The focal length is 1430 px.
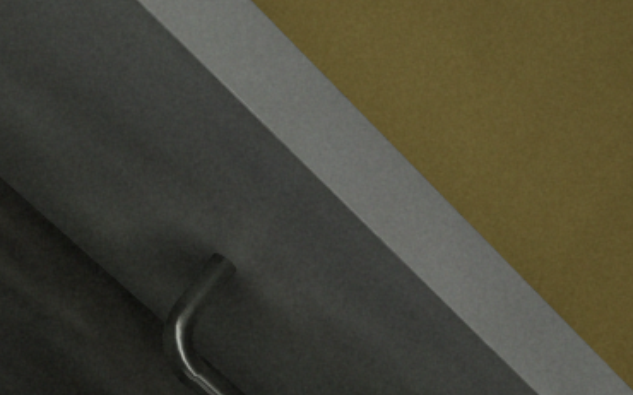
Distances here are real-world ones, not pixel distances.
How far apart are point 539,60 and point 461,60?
32mm

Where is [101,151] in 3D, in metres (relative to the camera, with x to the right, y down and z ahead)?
(-0.054, -0.012, 0.371)

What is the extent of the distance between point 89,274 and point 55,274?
27 millimetres

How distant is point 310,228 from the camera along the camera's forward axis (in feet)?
1.093

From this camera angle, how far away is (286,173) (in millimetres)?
318

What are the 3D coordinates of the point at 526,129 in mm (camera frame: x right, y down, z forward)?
(69, -22, 466)

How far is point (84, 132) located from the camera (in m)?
0.367

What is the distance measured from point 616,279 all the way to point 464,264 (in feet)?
0.545

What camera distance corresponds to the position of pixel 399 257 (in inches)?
12.53

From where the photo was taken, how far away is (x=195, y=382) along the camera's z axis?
1.219ft

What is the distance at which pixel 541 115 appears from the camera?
469 millimetres

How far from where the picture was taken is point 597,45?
1.591 feet

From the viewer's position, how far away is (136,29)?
1.002 ft

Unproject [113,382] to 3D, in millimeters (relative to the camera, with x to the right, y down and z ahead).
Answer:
(-158, 144, 1147)

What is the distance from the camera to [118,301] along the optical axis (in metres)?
1.156
